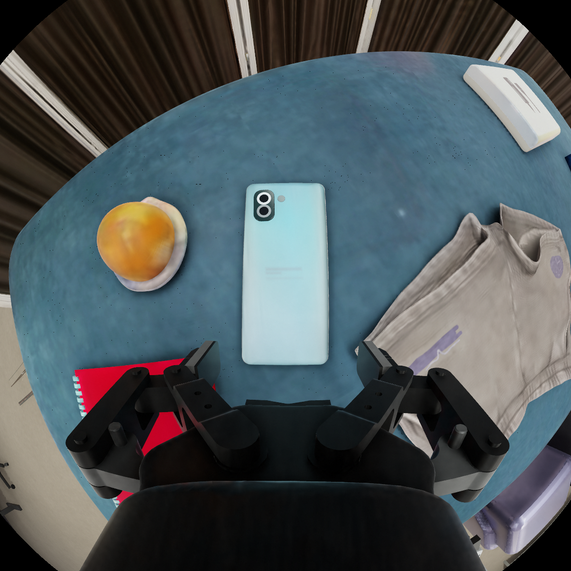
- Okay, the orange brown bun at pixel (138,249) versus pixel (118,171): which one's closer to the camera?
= orange brown bun at pixel (138,249)
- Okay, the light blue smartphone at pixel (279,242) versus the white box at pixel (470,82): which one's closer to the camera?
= light blue smartphone
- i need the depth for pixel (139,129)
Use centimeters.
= 23.8
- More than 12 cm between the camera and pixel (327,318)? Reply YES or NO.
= YES
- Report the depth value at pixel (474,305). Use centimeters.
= 19.9
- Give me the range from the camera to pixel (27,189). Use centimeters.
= 34.8
